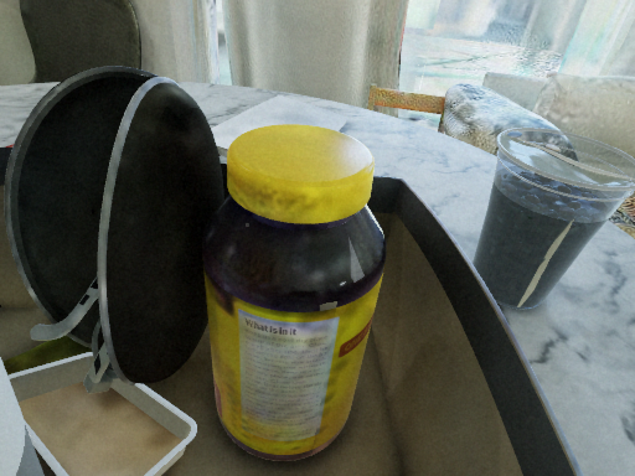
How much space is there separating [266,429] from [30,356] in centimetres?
15.6

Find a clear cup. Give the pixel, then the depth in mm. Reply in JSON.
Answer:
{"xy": [531, 226], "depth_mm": 281}

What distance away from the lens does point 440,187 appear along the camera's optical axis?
49.2 centimetres

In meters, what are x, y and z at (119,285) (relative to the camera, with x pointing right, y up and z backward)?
(-0.078, -0.019, -0.161)

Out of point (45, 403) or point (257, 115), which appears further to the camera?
point (257, 115)

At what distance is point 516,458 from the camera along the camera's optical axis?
13.4 cm

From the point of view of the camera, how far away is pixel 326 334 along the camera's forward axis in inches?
6.22

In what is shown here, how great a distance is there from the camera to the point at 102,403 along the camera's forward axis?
0.754 ft

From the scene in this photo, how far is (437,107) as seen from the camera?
53.76 inches

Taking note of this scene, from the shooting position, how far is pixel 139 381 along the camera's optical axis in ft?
0.699

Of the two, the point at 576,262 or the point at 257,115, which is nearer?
the point at 576,262

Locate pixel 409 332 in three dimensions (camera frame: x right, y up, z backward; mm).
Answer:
(52, -53, -229)

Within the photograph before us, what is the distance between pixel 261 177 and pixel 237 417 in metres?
0.126

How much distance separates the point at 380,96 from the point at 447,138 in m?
0.830

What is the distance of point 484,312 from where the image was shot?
164mm

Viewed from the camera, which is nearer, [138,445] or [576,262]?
[138,445]

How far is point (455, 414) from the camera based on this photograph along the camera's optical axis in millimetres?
174

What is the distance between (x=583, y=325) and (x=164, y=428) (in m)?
0.311
